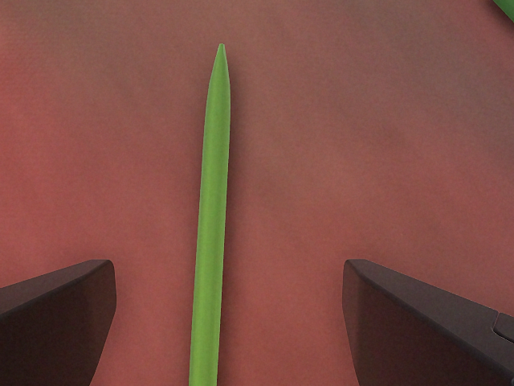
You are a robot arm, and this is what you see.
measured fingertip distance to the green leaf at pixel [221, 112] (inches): 1.9
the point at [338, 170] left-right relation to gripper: right
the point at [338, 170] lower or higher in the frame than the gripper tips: higher
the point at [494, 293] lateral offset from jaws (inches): right by 2.4
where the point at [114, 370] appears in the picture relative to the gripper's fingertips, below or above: below
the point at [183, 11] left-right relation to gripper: left
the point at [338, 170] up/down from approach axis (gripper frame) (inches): up by 0.7
